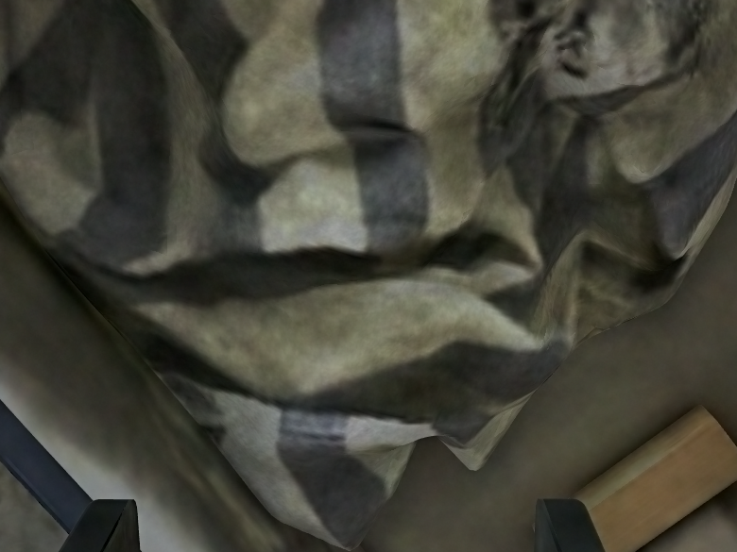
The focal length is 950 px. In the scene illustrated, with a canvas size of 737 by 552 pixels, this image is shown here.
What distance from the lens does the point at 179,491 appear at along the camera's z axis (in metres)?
0.26

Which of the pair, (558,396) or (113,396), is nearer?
(113,396)

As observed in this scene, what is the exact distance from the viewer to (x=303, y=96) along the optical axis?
23.5 centimetres

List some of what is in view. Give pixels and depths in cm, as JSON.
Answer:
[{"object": "wooden block", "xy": [613, 504], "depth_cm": 33.1}]

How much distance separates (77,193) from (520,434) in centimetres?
17.2

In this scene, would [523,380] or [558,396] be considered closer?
[523,380]

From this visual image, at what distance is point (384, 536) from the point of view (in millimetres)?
348

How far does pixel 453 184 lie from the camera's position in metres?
0.25

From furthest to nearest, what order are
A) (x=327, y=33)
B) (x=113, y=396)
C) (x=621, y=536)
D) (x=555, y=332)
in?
(x=621, y=536)
(x=555, y=332)
(x=113, y=396)
(x=327, y=33)

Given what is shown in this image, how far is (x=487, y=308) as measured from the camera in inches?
10.64

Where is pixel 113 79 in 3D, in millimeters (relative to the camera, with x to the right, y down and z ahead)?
(-72, -56, 271)

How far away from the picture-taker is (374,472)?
0.29m

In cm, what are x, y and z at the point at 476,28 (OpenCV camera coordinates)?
(2.6, -6.1, 23.4)

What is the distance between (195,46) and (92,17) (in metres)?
0.05

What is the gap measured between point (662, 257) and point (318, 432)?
10.8cm

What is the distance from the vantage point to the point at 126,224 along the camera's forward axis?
27.3 cm

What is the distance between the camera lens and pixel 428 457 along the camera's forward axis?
1.118ft

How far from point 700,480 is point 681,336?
51 mm
